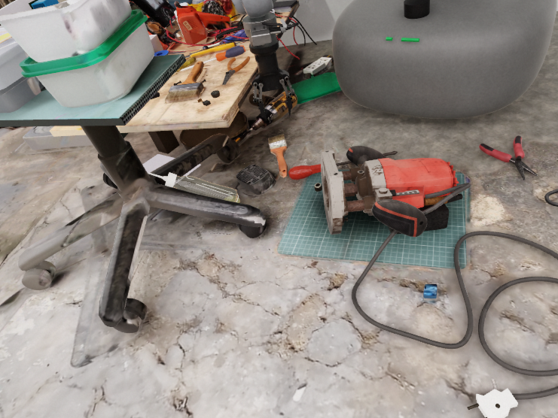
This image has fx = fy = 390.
Prompt: Compare the depth of the dark grey power cord @ [495, 404] and the wheeled stand @ [114, 311]. Which is farther?
Response: The wheeled stand.

Prompt: The spot at [388, 19] or the narrow orange paintbrush @ [280, 145], farther from camera?
Response: The narrow orange paintbrush @ [280, 145].

Prompt: So how far is the narrow orange paintbrush @ [280, 145] from the wheeled stand @ [114, 311]?
Response: Around 60.4cm.

